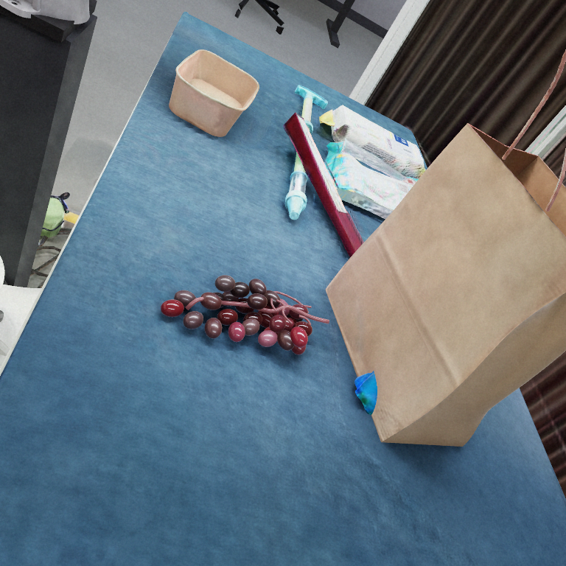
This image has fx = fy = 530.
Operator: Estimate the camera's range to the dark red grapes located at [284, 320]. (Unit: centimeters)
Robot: 53.3
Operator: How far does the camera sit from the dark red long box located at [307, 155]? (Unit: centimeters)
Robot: 80.6
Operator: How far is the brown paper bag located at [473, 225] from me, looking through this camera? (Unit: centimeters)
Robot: 47.8
